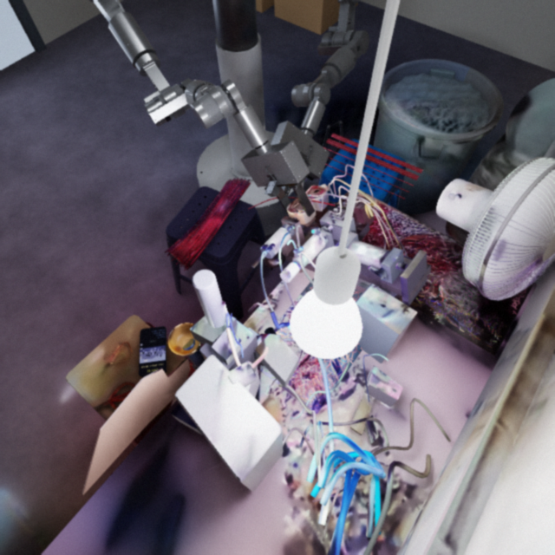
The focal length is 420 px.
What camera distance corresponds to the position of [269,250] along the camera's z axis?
961mm

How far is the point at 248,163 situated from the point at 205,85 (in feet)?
0.649

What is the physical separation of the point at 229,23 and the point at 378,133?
86.9 centimetres

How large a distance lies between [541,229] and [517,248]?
0.192 ft

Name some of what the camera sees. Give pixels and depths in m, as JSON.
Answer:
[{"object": "black smartphone", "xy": [152, 354], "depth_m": 1.297}, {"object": "rectangular box", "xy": [218, 378], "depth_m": 0.706}, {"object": "tan wooden board", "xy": [94, 374], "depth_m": 1.279}]

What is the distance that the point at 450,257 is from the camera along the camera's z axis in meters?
1.122

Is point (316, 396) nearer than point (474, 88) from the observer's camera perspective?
Yes

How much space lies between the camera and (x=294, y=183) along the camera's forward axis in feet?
3.119

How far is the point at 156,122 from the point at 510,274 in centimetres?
93.5

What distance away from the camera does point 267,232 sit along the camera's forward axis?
2017 mm

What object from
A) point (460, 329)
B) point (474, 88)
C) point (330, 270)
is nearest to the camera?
point (330, 270)

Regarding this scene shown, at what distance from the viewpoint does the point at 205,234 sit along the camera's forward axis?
1512 millimetres

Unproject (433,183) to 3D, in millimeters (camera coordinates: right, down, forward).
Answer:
(719, -435, 1923)

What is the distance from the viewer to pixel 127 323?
1363 millimetres

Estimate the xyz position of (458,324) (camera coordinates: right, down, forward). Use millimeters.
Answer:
(445, 116, 1023)

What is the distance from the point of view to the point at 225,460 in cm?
64.1

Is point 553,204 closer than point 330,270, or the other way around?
point 330,270

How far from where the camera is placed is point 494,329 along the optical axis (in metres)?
1.019
